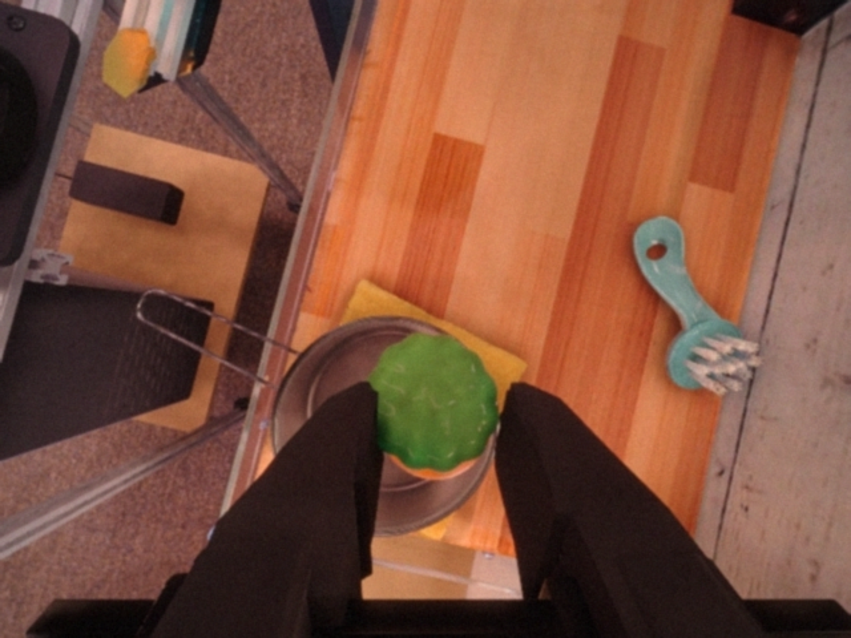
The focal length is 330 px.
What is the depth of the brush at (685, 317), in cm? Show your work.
Actual size ≈ 9.1 cm
Opposite edges: (633, 239), (733, 390)
Size in the image = √((733 − 633)² + (390 − 239)²) = 181 px
Distance = focal length × actual size / size in the image = 330 × 9.1 / 181 = 16.6 cm
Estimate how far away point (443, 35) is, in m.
0.184
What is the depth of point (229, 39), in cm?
69.9
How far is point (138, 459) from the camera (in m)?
0.383
